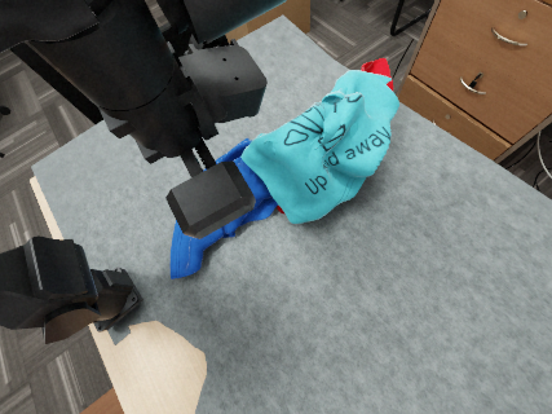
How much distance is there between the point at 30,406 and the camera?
1.036 meters

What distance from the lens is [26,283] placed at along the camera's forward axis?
22.7 cm

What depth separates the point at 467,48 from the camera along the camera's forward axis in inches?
35.73

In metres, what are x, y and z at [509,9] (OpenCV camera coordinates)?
(0.684, -0.578, 0.755)

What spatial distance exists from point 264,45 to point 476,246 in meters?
0.545

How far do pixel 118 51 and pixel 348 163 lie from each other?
292mm

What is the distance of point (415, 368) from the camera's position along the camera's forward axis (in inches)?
12.36

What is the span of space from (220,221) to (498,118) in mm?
1205

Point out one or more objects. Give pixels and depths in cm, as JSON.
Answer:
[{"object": "wooden furniture", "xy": [440, 60], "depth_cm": 101.0}, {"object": "turquoise shirt", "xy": [336, 137], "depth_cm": 33.3}]

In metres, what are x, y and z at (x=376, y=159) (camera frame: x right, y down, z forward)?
(0.136, -0.064, 0.349)

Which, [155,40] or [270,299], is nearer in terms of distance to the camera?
[155,40]

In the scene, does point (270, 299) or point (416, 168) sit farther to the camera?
point (416, 168)

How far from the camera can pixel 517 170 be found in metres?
1.180

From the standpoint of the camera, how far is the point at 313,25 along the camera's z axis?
1702 millimetres

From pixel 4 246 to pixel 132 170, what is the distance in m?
1.460

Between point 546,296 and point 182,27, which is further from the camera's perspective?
point 546,296

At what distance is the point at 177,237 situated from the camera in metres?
0.407

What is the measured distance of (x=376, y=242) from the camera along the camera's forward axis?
0.375m
